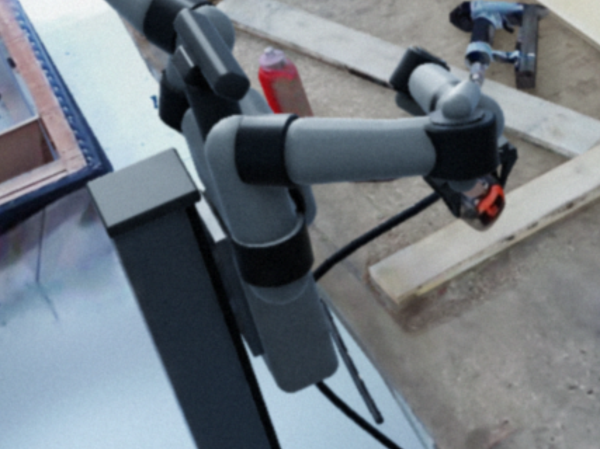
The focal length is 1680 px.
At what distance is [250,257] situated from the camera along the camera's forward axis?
6.654 ft

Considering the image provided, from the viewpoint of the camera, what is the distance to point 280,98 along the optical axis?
2.638 metres

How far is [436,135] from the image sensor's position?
1.893m

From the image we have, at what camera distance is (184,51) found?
2058 millimetres

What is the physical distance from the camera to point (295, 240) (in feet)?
6.646

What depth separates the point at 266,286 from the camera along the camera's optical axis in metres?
2.048

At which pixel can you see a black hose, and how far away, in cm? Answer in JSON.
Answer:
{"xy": [335, 399], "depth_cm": 272.0}

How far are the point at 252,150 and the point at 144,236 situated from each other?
0.247m

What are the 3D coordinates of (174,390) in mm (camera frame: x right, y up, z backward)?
(-171, -228, -2297)

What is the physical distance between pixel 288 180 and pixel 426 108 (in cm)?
22.8

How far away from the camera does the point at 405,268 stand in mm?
2418

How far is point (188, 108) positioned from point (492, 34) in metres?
0.719

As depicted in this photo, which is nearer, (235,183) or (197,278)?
(235,183)

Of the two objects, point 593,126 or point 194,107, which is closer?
point 194,107

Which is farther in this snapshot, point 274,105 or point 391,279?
point 274,105

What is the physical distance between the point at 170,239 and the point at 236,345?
0.232m

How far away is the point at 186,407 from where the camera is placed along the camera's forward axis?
7.610ft

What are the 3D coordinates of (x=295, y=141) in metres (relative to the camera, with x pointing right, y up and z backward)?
(-0.005, 0.096, -1.930)
